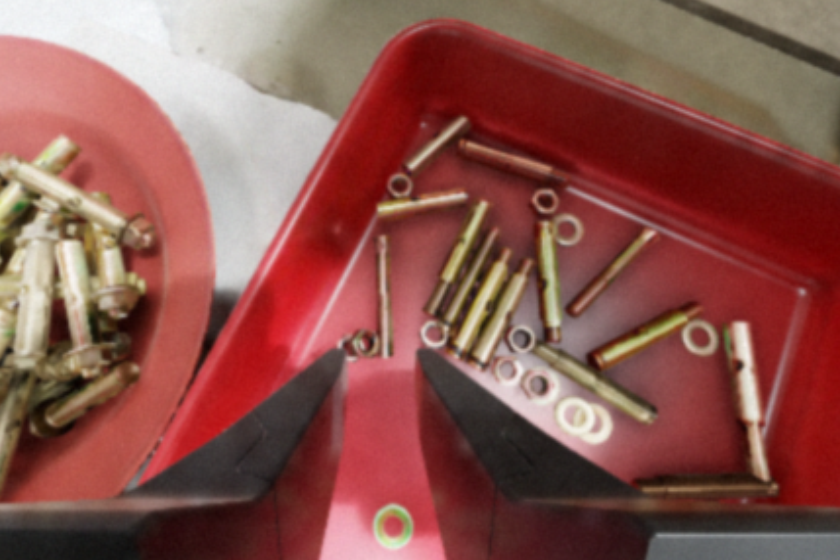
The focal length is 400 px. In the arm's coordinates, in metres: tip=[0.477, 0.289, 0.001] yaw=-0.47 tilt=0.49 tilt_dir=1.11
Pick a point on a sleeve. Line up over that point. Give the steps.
Sleeve: at (410, 163)
Where the gripper would land: (381, 358)
Gap right in the picture ≈ 0.014 m
Gap up in the picture ≈ 0.090 m
Picture right, in the arm's axes = (cos(yaw), sin(yaw)) = (cos(-0.47), sin(-0.47)) = (0.892, -0.453)
Picture up, in the arm's axes = (-sin(yaw), cos(yaw)) = (0.453, 0.892)
Move = gap right × picture right + gap up × picture up = 0.014 × (0.892, -0.453) + 0.090 × (0.453, 0.892) = (0.053, 0.074) m
Goal = tip + move = (0.477, 0.289) + (0.053, 0.074) = (0.530, 0.363) m
Length of the move = √(0.053² + 0.074²) = 0.091 m
Lined up before moving (within 0.02 m)? 0.091 ≥ 0.02, so no
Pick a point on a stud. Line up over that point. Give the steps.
Stud: at (382, 280)
Where the gripper would land: (381, 358)
Gap right in the picture ≈ 0.001 m
Gap up in the picture ≈ 0.034 m
Picture right, in the arm's axes = (cos(yaw), sin(yaw)) = (cos(-0.47), sin(-0.47)) = (0.892, -0.453)
Picture up, in the arm's axes = (-sin(yaw), cos(yaw)) = (0.453, 0.892)
Move = gap right × picture right + gap up × picture up = 0.001 × (0.892, -0.453) + 0.034 × (0.453, 0.892) = (0.016, 0.030) m
Goal = tip + move = (0.477, 0.289) + (0.016, 0.030) = (0.493, 0.319) m
Length of the move = √(0.016² + 0.030²) = 0.034 m
Lined up before moving (within 0.02 m)? 0.034 ≥ 0.02, so no
